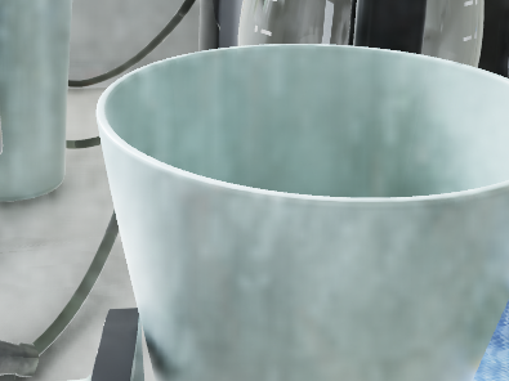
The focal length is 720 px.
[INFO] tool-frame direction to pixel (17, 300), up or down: down
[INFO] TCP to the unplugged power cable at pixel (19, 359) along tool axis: 7 cm
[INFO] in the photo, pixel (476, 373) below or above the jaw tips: below
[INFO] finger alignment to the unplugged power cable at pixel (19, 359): 9 cm left, 5 cm down
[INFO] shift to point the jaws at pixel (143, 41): 6 cm left, 3 cm up
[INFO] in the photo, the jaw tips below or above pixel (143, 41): below
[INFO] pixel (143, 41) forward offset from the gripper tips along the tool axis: 43 cm
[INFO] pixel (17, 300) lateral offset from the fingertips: 10 cm left
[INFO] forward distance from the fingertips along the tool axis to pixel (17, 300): 13 cm
